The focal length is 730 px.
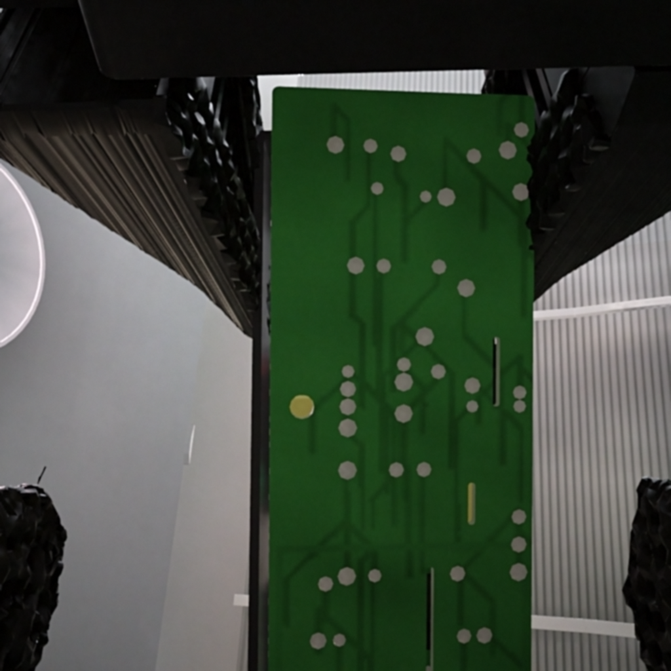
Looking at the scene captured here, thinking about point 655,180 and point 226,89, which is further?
point 226,89

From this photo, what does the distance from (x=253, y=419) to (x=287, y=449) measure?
0.92 inches

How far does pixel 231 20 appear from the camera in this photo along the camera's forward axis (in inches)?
2.51

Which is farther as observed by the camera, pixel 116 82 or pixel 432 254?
pixel 432 254

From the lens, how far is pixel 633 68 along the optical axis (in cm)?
6.8

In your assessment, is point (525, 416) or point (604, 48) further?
point (525, 416)

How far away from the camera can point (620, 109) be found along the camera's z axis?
0.071 meters

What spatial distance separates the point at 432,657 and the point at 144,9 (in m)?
0.085

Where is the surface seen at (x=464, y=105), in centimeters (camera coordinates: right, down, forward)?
(1.7, -3.1, 9.8)

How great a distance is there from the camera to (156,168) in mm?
79

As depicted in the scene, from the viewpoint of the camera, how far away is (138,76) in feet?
0.223

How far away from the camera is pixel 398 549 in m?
0.097

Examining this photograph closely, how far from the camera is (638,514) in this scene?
10.2 cm

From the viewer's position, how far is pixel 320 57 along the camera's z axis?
6.7cm

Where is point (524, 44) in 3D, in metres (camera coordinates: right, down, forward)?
(0.017, -0.026, 0.065)

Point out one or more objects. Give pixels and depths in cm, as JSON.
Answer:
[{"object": "green circuit board", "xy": [450, 547], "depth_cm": 9.8}]

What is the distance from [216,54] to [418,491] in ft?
0.197

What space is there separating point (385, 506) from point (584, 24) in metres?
0.062
